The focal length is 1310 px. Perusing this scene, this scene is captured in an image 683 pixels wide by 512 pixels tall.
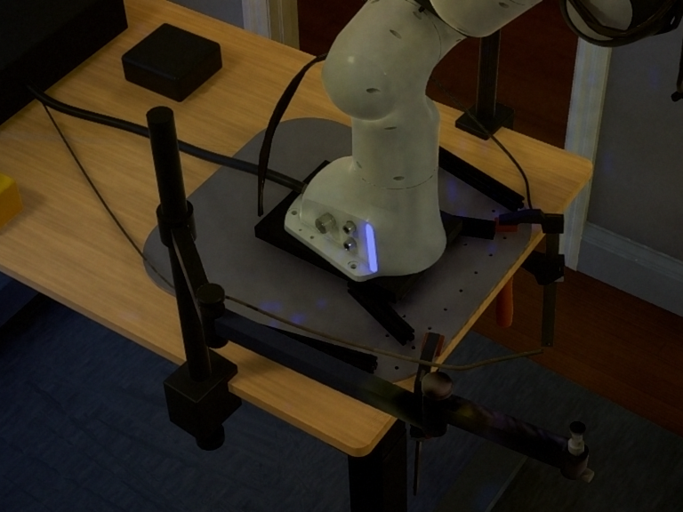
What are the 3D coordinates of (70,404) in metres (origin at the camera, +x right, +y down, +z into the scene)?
(-0.540, 0.295, 2.614)

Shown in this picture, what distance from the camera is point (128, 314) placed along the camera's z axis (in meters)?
1.759

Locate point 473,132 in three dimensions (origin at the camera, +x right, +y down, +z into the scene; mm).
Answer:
(200, -188, 1992)

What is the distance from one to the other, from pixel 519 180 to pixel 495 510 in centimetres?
76.1

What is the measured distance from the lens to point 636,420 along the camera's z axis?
8.383 ft

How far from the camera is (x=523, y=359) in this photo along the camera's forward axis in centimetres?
267.3

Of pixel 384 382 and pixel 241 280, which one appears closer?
pixel 384 382

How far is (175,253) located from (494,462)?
1084 mm

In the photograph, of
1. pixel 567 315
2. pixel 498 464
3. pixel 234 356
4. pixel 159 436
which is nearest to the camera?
pixel 234 356

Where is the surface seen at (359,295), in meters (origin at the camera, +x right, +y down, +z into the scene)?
(0.024, 0.052, 1.733)

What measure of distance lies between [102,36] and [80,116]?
0.670 ft

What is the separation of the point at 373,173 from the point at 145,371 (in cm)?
116.9

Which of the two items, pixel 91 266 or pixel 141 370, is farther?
pixel 141 370

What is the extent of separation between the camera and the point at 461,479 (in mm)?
2370

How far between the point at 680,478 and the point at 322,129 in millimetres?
1005

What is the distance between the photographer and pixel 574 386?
8.597 feet

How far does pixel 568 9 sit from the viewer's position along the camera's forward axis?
128.2 centimetres

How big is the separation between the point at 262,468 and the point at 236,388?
33.82 inches

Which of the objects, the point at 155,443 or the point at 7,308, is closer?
the point at 155,443

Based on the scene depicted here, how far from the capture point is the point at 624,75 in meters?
2.480

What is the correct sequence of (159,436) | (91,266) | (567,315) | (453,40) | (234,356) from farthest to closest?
(567,315) → (159,436) → (91,266) → (234,356) → (453,40)

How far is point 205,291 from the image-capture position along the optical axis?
1319 mm

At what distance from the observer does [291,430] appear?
100.59 inches
